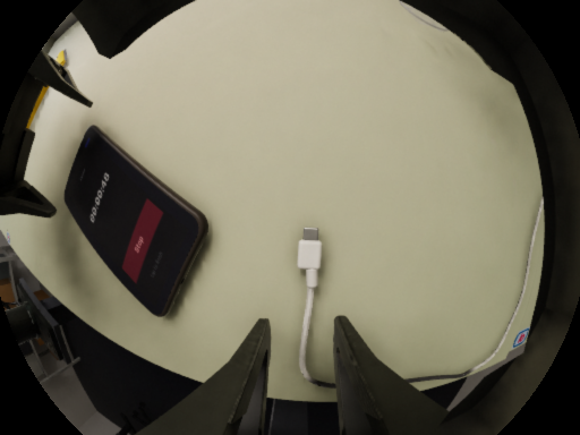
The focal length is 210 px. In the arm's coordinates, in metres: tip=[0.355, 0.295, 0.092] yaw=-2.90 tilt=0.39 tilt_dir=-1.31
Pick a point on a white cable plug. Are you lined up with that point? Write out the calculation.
White cable plug: pixel (310, 241)
Going straight down, the gripper lands at: (301, 303)
Gap right in the image ≈ 0.005 m
Gap up in the image ≈ 0.039 m
Image right, in the arm's axes = (cos(yaw), sin(yaw)) = (cos(-2.90), sin(-2.90)) = (-0.971, -0.239)
Image up, in the arm's axes = (-sin(yaw), cos(yaw)) = (0.239, -0.971)
Move = gap right × image right + gap up × image up = 0.005 × (-0.971, -0.239) + 0.039 × (0.239, -0.971) = (0.004, -0.039) m
Goal = tip + move = (0.355, 0.295) + (0.004, -0.039) = (0.359, 0.256) m
Distance to move = √(0.004² + (-0.039)²) = 0.039 m
Lined up (within 0.02 m)? 0.039 ≥ 0.02, so no
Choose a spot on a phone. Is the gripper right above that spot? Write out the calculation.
Phone: pixel (111, 184)
Going straight down, the gripper lands at: (301, 303)
Gap right in the image ≈ -0.138 m
Gap up in the image ≈ 0.079 m
Image right, in the arm's axes = (cos(yaw), sin(yaw)) = (cos(-2.90), sin(-2.90)) = (-0.971, -0.239)
Image up, in the arm's axes = (-sin(yaw), cos(yaw)) = (0.239, -0.971)
Move = gap right × image right + gap up × image up = -0.138 × (-0.971, -0.239) + 0.079 × (0.239, -0.971) = (0.153, -0.044) m
Goal = tip + move = (0.355, 0.295) + (0.153, -0.044) = (0.508, 0.251) m
Distance to move = √(0.153² + (-0.044)²) = 0.159 m
Lined up (within 0.02 m)? 0.159 ≥ 0.02, so no
